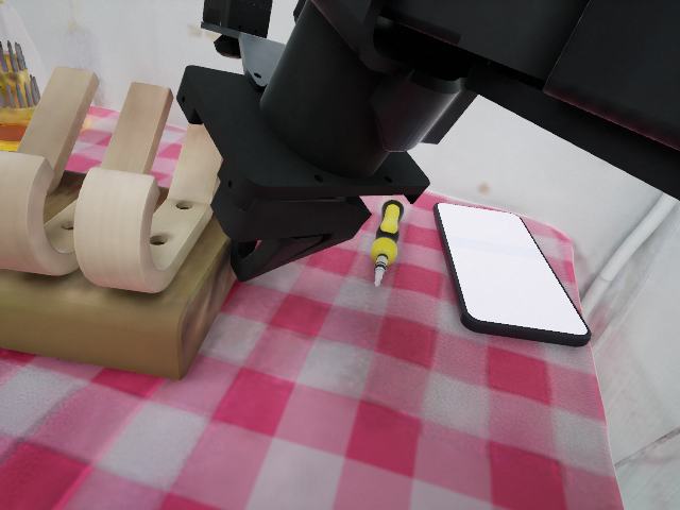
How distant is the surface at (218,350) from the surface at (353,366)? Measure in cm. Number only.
6.8

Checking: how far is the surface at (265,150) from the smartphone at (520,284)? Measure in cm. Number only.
21.1

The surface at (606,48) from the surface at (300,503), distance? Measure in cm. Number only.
16.7

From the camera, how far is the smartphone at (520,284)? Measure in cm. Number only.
30.1

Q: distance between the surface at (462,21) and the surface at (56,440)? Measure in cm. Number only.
20.1

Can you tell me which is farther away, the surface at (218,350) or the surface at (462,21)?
surface at (218,350)

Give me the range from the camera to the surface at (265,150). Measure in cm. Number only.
16.1

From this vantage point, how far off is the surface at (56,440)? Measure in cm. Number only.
17.4

